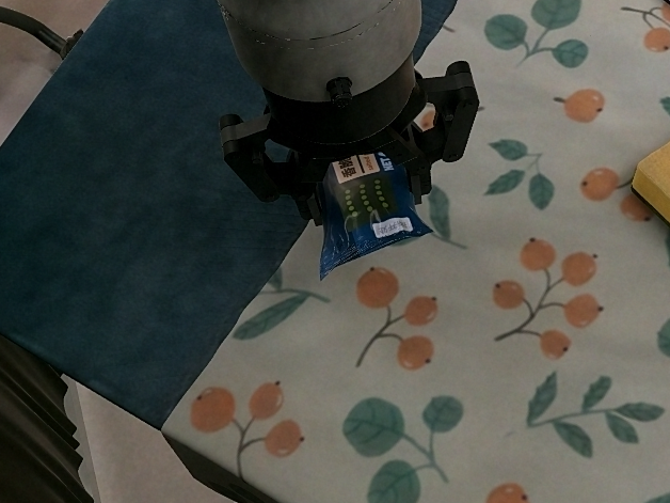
pixel <340, 221> compared to pixel <278, 107>, nearer: pixel <278, 107>
pixel <275, 80> compared to pixel <381, 138>, nearer: pixel <275, 80>
pixel <656, 190> compared to pixel <382, 52>, nearer: pixel <382, 52>
pixel <428, 99> range from camera (mm): 555
